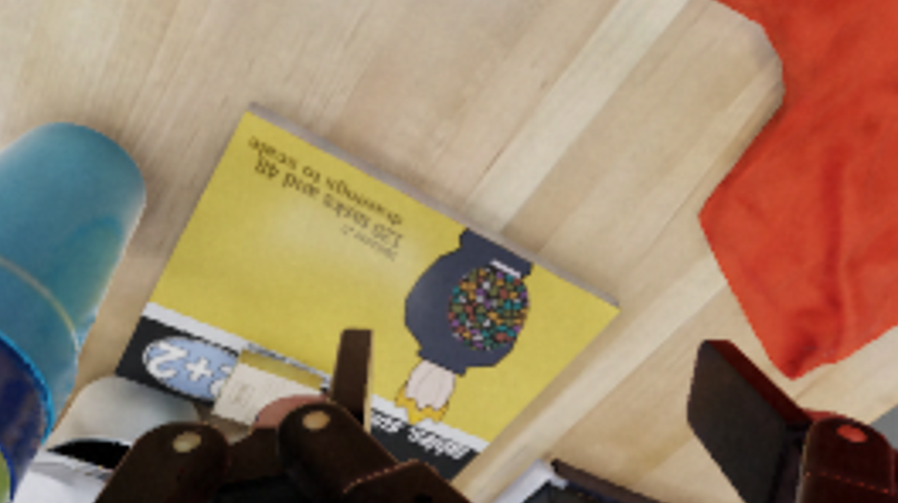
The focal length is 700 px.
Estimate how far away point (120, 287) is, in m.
0.39
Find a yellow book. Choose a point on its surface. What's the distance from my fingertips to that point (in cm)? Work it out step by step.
Where the fingertips would meet: at (529, 356), depth ≈ 16.7 cm
Yellow book: at (280, 249), depth ≈ 36.7 cm
Ahead = object depth − fingertip depth = 36.7 − 16.7 = 20.0 cm
Right of the fingertips ≈ -10.3 cm
Down from the fingertips ≈ -3.3 cm
Straight-line distance = √(ahead² + right² + down²) = √(20.0² + (-10.3)² + (-3.3)²) = 22.7 cm
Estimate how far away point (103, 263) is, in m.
0.29
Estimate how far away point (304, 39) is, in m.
0.32
